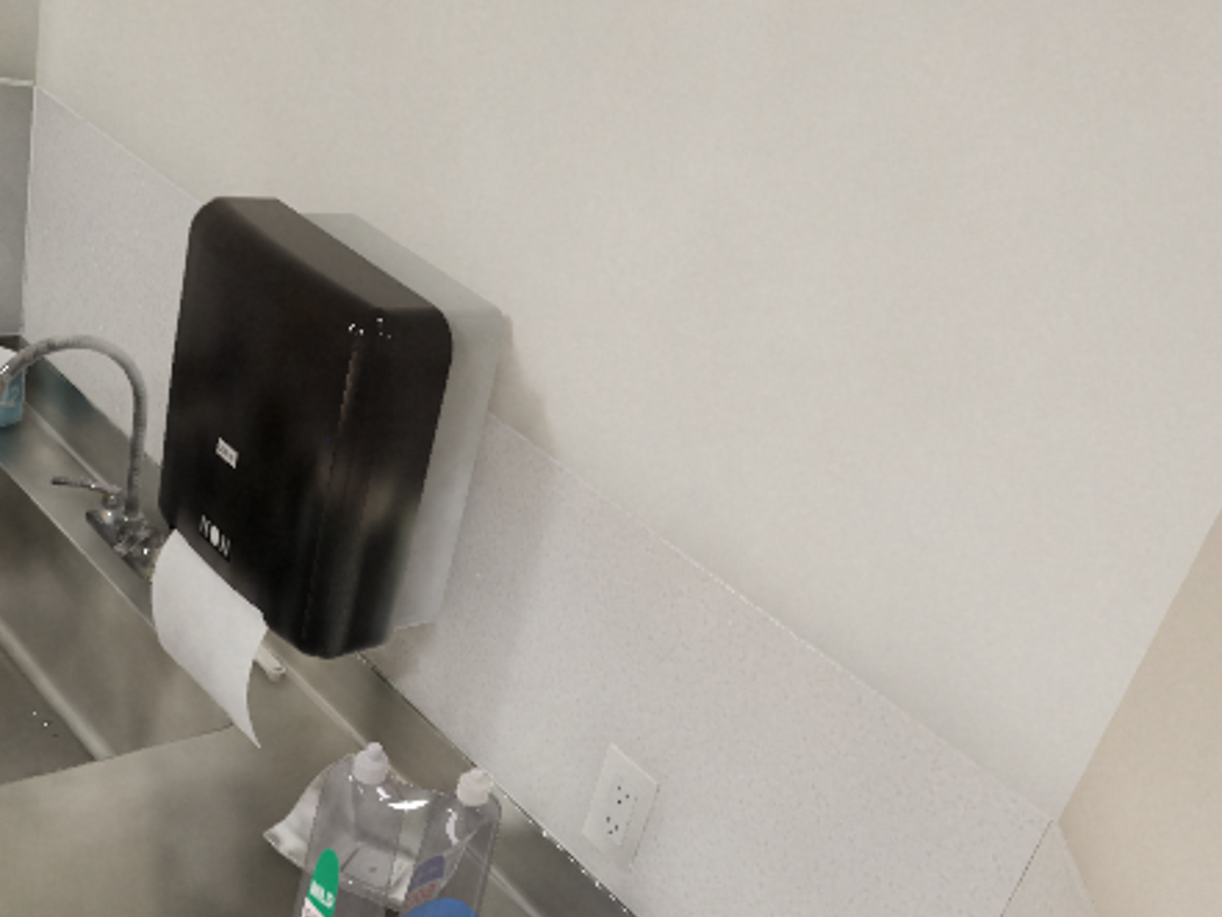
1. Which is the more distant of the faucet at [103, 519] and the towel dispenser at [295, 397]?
That's the faucet.
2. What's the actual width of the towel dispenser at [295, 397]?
I'd estimate 0.32 m.
